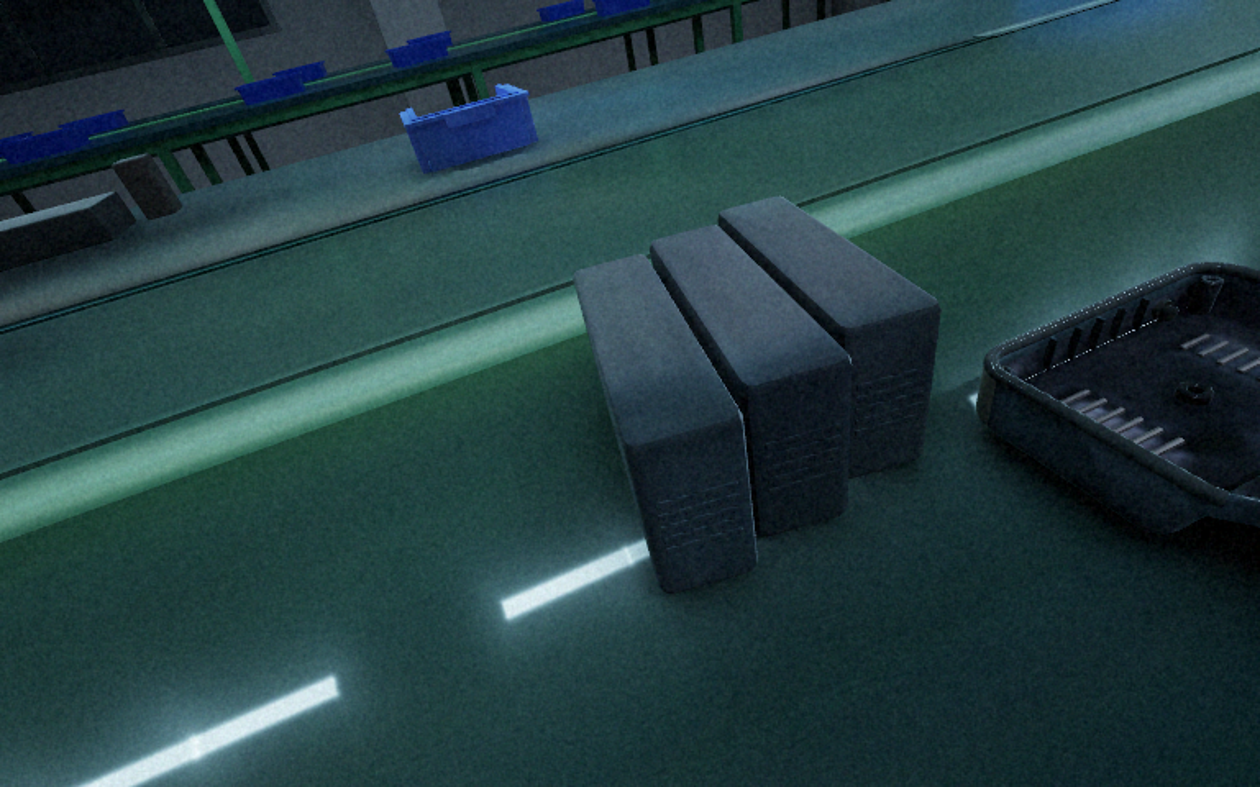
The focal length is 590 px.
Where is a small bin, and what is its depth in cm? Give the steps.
Pixel: (451, 135)
Edges: (411, 142), (529, 111)
Span in the image = sqrt((529 - 411)^2 + (142 - 111)^2) = 122 px
Real span: about 13.4 cm
Depth = focal length * real span / span in the image = 590 * 13.4 / 122 = 64.8 cm
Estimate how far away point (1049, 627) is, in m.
0.13
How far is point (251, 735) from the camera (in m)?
0.15
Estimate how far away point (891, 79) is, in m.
0.60
